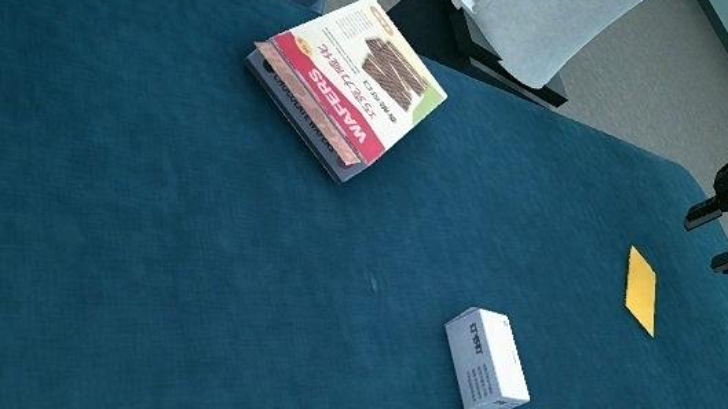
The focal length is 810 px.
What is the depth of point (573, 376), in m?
0.627
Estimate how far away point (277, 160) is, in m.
0.498
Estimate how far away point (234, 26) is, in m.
0.536
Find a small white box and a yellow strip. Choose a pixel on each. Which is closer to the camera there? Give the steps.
Small white box: at (501, 384), depth ≈ 49.4 cm
Yellow strip: at (639, 288), depth ≈ 80.4 cm
Compare the depths: 49.4 < 80.4
Answer: small white box
